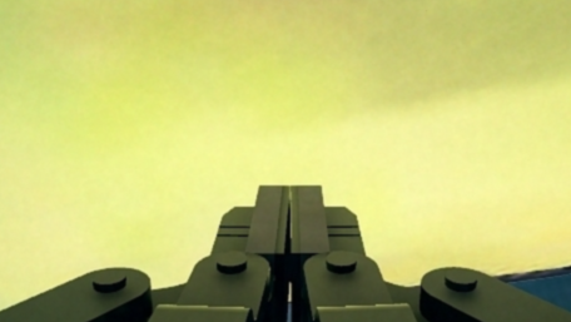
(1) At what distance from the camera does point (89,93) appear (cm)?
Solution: 20.1 cm
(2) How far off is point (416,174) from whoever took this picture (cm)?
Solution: 23.1 cm
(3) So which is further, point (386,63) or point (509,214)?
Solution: point (509,214)
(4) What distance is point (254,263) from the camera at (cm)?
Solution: 11.5 cm
